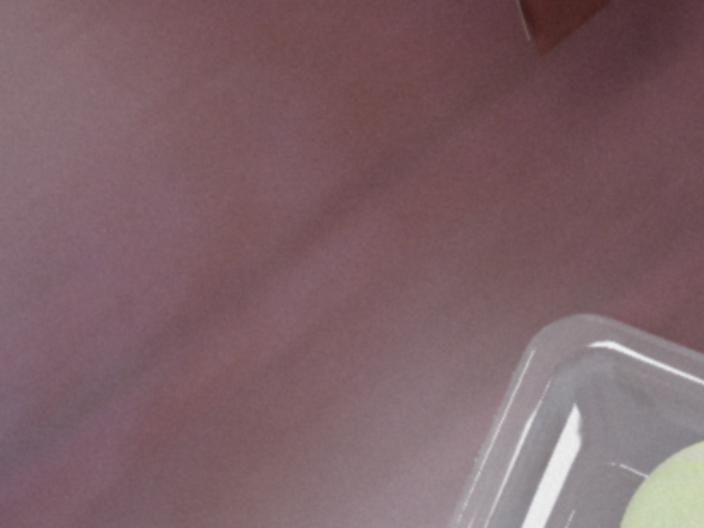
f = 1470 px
[request] Please give distance of the spot at 609,64 from the spot at 359,294. [centimeters] Round it. Just the number.
[reply] 12
[request] What's the camera's distance to the spot at 375,190? [centimeters] Round it. Just the number.
[reply] 51
[request] In this image, is the spot at 354,291 over 20 centimetres away from the camera? Return a boolean.
[reply] True
[request] What's the camera depth reading for the spot at 163,24? [centimeters] Round it. Just the number.
[reply] 54
[request] What depth would a depth sensor at the camera report for the spot at 74,491? [centimeters] Round it. Just the number.
[reply] 50
